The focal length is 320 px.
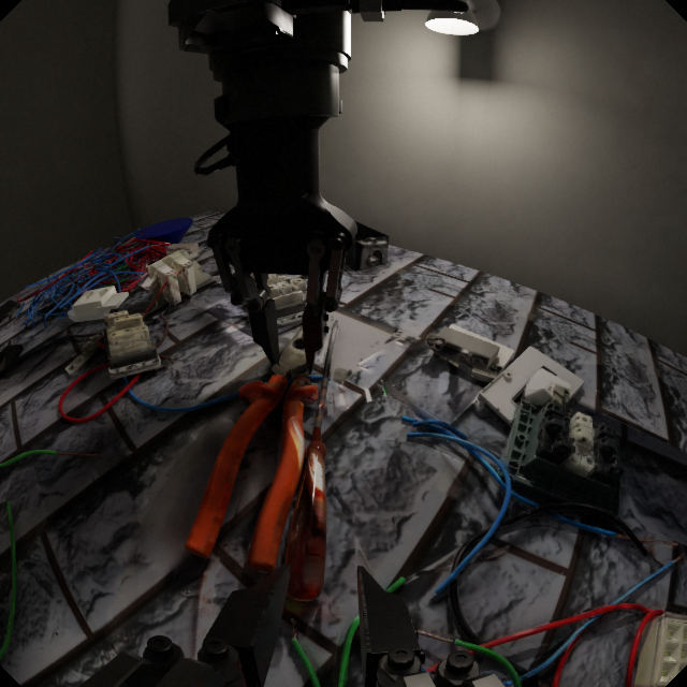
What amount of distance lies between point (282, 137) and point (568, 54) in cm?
39.8

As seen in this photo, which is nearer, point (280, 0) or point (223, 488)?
point (280, 0)

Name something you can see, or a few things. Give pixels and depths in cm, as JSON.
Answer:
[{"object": "dark red screwdriver", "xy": [311, 523], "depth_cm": 14.5}, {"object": "orange handled pliers", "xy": [234, 449], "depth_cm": 18.4}, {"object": "white frame plate", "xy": [523, 374], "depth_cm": 24.9}]

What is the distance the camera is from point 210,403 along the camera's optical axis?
0.230 meters

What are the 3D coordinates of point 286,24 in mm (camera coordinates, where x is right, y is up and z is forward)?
(-23, 126, 82)

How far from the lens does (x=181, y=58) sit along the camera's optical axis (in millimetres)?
564

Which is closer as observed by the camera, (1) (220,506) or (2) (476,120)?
(1) (220,506)

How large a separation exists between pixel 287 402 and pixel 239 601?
0.151 meters

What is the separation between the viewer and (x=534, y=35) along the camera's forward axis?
0.723 ft

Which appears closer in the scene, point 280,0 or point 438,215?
point 280,0

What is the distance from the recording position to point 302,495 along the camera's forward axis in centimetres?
16.0

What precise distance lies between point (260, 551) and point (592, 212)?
18.83 inches

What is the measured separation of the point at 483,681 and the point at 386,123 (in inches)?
21.79

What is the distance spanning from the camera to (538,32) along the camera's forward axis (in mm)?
214

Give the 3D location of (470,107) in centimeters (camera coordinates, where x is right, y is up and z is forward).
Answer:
(17.0, 31.6, 33.1)

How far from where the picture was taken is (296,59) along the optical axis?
10.3 cm

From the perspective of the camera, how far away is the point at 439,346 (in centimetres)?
25.6

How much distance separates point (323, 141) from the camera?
49.4 cm
